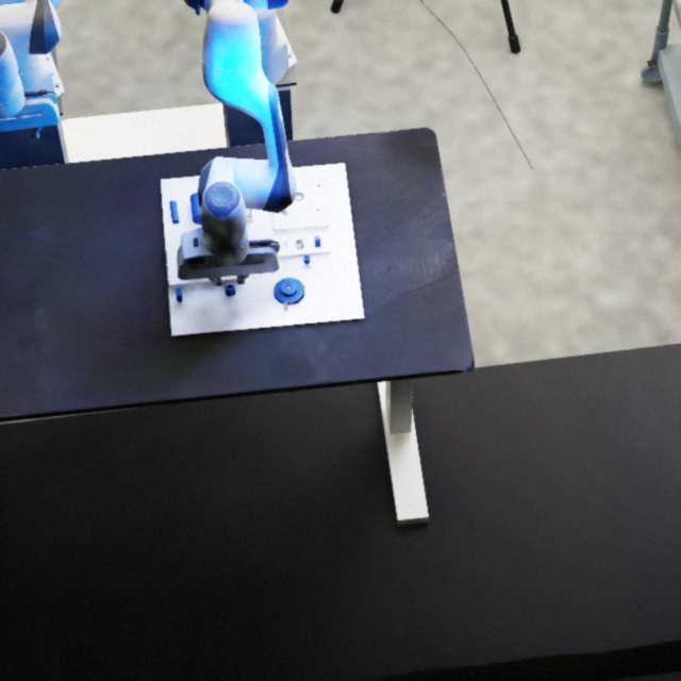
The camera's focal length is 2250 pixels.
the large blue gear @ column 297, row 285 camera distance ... 14.8 ft
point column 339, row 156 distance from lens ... 15.4 ft
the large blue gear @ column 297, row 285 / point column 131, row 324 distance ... 1.1 ft
